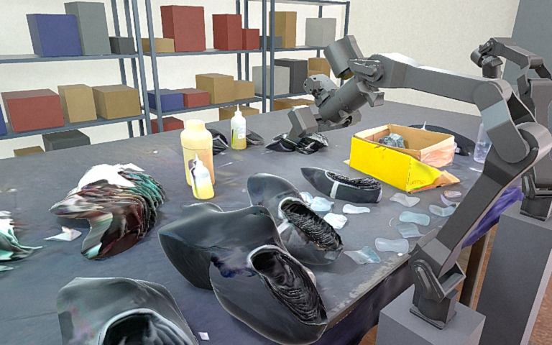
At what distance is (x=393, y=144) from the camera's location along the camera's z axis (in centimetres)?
138.1

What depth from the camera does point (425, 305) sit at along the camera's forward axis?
0.687 metres

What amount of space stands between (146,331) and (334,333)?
1.149ft

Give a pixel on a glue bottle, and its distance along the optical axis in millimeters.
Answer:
[236,138], 1605 millimeters

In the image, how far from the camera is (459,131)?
6.382 ft

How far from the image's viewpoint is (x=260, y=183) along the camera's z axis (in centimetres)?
92.8

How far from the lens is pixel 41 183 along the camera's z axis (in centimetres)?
124.5

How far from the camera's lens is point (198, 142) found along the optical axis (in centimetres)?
117.8

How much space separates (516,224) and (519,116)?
0.658 m

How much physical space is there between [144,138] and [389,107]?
5.209 ft

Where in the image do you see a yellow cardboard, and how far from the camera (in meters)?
(387, 165), 1.248 meters

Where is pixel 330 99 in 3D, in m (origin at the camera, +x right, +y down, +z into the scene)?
(0.109, -0.146, 0.751)

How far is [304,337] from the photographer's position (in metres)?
0.596

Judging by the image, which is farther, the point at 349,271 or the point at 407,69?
the point at 349,271

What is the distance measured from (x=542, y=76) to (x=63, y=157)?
5.593 feet

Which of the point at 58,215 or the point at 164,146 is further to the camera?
the point at 164,146

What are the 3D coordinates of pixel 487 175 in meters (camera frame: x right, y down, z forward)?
(0.317, 0.005, 0.560)

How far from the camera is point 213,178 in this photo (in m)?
1.256

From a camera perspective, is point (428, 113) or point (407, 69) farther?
point (428, 113)
